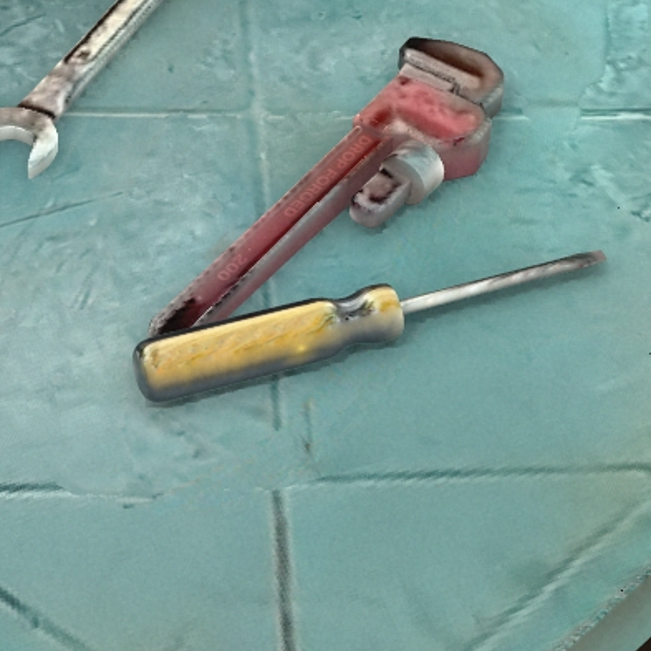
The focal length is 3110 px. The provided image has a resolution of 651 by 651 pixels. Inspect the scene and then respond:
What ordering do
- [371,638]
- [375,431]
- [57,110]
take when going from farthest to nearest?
[57,110] → [375,431] → [371,638]

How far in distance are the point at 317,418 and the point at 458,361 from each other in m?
0.055

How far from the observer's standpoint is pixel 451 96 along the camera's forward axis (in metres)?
1.106

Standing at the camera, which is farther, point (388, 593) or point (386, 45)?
point (386, 45)

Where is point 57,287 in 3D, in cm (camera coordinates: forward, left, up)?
(105.4, 9.1, 1.3)

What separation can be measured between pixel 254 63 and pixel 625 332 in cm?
18.5

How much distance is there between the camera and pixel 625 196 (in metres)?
1.102

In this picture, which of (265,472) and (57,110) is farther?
(57,110)

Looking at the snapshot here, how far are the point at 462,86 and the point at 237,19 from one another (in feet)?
0.318

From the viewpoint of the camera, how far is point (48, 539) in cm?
97.4

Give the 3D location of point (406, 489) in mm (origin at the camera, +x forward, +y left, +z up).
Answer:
(997, -26, -53)

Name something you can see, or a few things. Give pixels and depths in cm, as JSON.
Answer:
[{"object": "red pipe wrench", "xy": [395, 138], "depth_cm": 109.5}, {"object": "yellow black screwdriver", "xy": [298, 335], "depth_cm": 101.7}]

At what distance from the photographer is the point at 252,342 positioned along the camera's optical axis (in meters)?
1.013

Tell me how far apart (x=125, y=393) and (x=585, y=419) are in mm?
152

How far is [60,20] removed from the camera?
3.788 ft

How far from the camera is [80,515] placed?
0.982 metres

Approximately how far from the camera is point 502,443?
1013 mm

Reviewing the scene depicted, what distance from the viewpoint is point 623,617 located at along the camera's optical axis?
97.7cm
